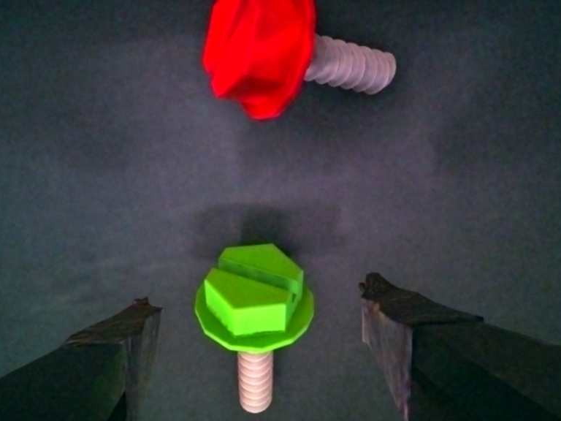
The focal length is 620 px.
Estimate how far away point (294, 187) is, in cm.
18.1
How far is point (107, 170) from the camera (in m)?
0.175
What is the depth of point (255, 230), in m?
0.186
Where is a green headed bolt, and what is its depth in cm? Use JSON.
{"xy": [233, 312], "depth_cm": 16.0}
